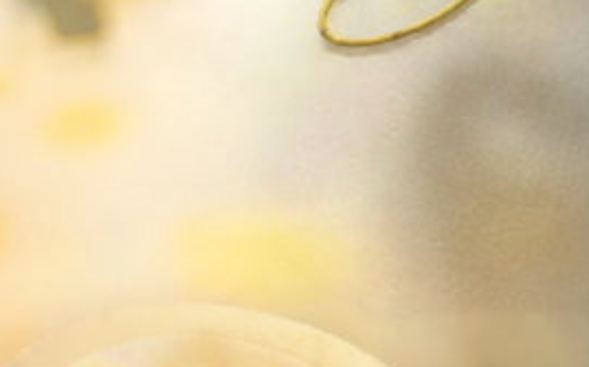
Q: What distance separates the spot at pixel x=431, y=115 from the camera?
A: Seen from the camera, the spot at pixel x=431, y=115 lies at a depth of 78.7 cm.
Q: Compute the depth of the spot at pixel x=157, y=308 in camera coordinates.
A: Along the camera's viewing axis, the spot at pixel x=157, y=308 is 73.1 cm out.
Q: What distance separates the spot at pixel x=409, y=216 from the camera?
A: Seen from the camera, the spot at pixel x=409, y=216 lies at a depth of 77.2 cm.
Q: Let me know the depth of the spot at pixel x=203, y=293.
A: The camera sees the spot at pixel x=203, y=293 at a depth of 76.1 cm.
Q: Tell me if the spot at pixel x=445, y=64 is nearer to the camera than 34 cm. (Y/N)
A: N.
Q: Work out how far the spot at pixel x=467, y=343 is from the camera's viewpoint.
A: Looking through the camera, the spot at pixel x=467, y=343 is about 75.2 cm away.
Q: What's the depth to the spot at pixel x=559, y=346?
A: The spot at pixel x=559, y=346 sits 75.1 cm from the camera.
